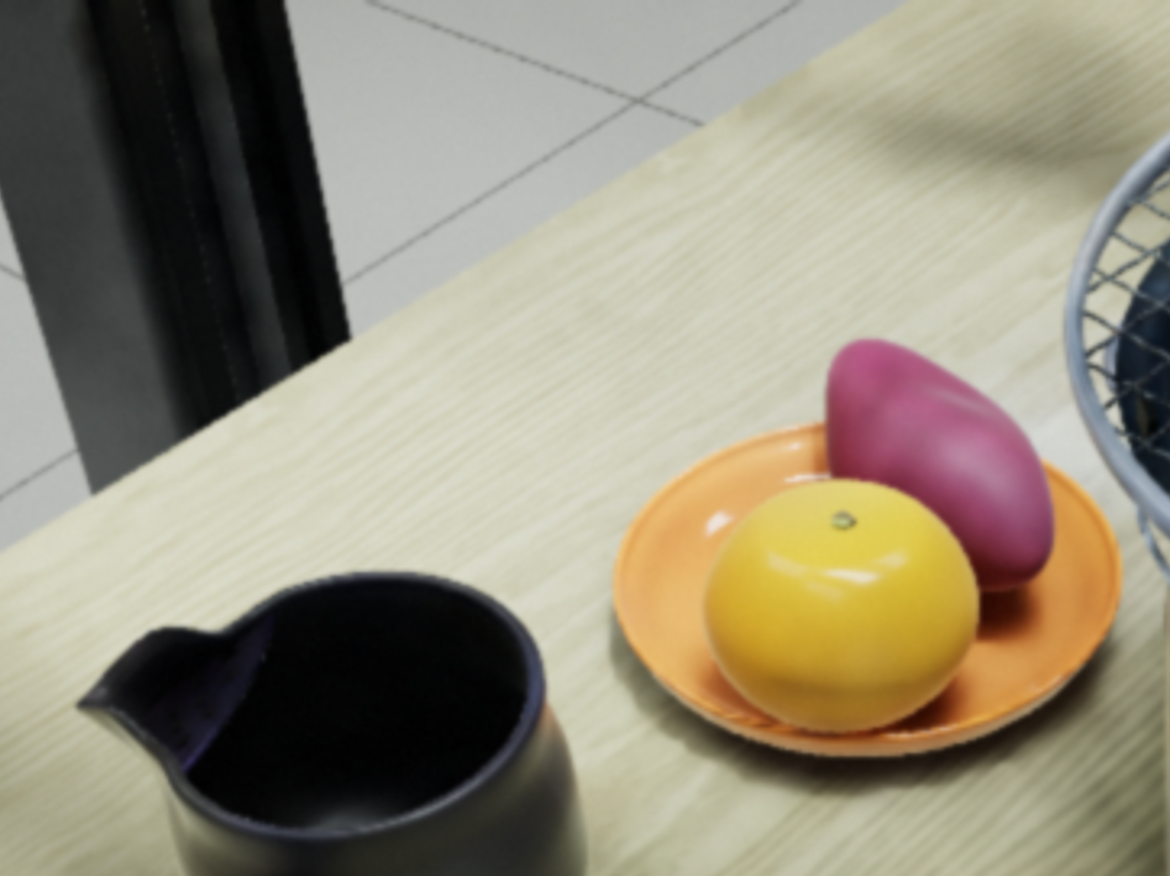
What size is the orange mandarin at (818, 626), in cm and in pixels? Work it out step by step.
True span ≈ 7.2 cm
Edges: (746, 699), (931, 514)
Span in the image = √((931 − 746)² + (699 − 514)²) = 262 px
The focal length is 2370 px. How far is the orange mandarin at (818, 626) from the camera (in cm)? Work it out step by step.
Distance from the camera = focal length × true span / span in the image = 2370 × 7.2 / 262 = 65.1 cm
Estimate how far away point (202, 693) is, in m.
0.602
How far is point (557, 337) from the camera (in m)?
0.843
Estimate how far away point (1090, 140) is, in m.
0.911
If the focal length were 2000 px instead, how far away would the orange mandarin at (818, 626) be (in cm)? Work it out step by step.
Distance from the camera = focal length × true span / span in the image = 2000 × 7.2 / 262 = 55.0 cm
